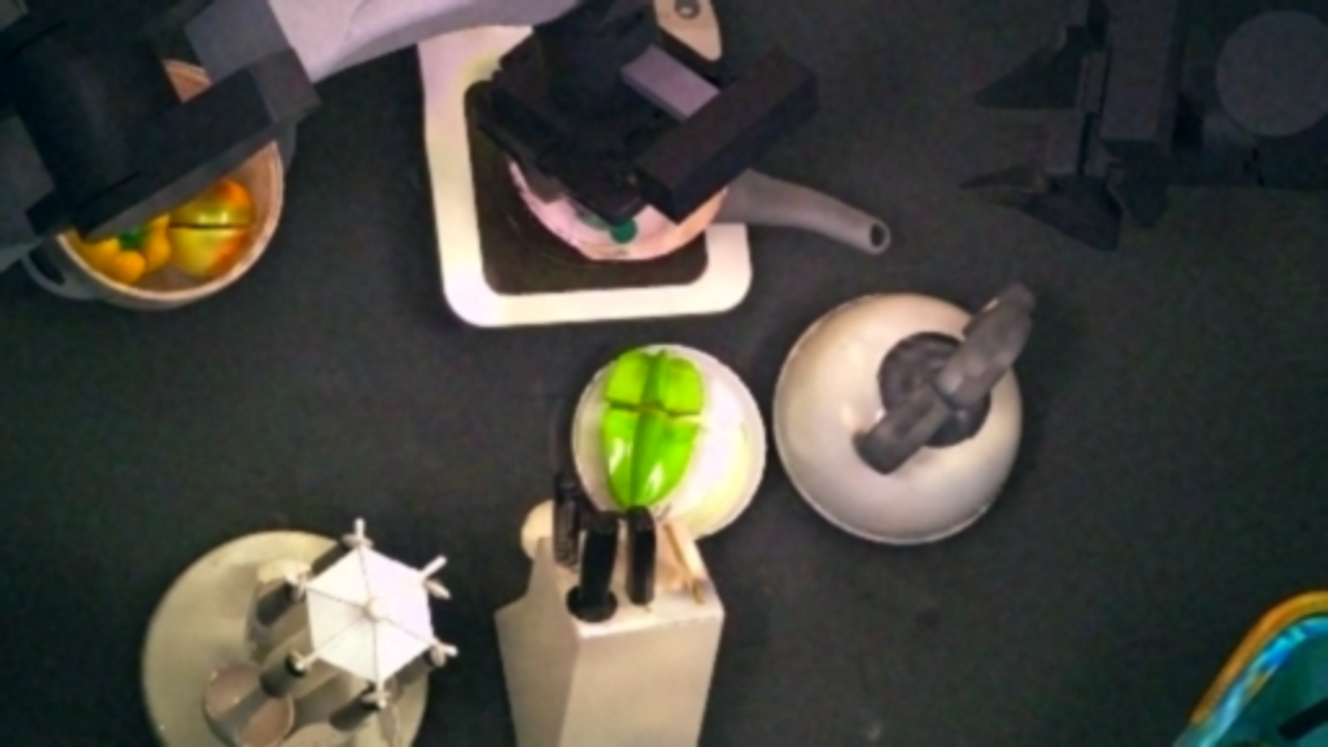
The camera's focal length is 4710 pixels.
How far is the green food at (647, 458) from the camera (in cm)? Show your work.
Real size ~ 4.0 cm
Endpoints: (607, 457), (689, 461)
Apparent size = sqrt((689 - 607)**2 + (461 - 457)**2) = 82 px
Distance = focal length * real size / apparent size = 4710 * 4.0 / 82 = 229.8 cm
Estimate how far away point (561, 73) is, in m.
2.139
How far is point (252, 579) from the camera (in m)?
2.236
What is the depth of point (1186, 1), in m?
2.070
